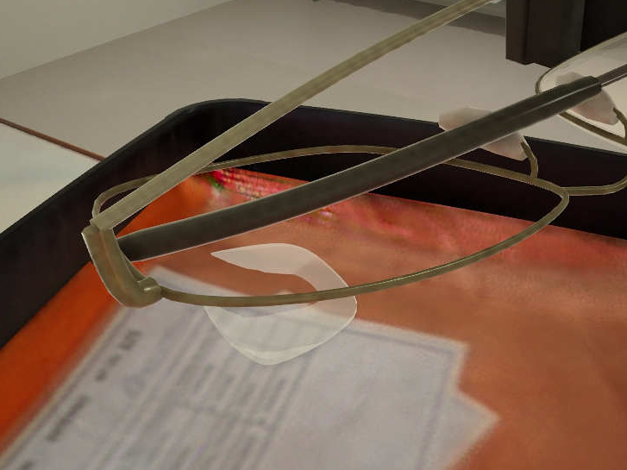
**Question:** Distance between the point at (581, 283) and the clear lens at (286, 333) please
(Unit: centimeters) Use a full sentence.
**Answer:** The straight-line distance between the point at (581, 283) and the clear lens at (286, 333) is 8.4cm.

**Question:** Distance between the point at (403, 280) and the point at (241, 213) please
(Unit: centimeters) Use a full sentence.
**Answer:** The straight-line distance between the point at (403, 280) and the point at (241, 213) is 2.0cm.

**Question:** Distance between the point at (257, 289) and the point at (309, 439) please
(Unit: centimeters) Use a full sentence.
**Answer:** The straight-line distance between the point at (257, 289) and the point at (309, 439) is 5.7cm.

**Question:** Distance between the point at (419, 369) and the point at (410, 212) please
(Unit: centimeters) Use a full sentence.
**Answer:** The straight-line distance between the point at (419, 369) and the point at (410, 212) is 6.0cm.

